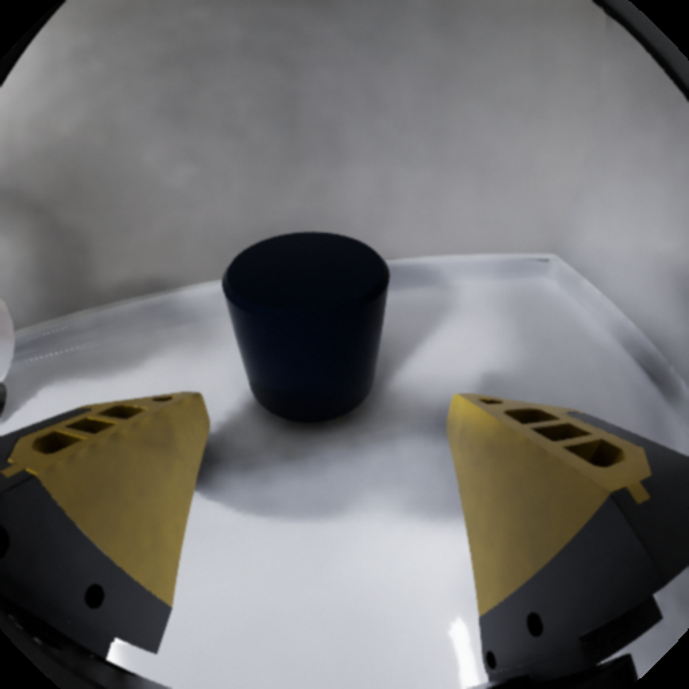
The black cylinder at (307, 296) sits eight centimetres from the camera.
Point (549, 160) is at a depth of fifteen centimetres.
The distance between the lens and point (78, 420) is five centimetres.
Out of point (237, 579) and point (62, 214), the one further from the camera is point (237, 579).
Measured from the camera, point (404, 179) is fourteen centimetres away.
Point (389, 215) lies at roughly fifteen centimetres from the camera.
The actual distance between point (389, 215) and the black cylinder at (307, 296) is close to ten centimetres.
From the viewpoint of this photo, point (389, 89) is eleven centimetres away.
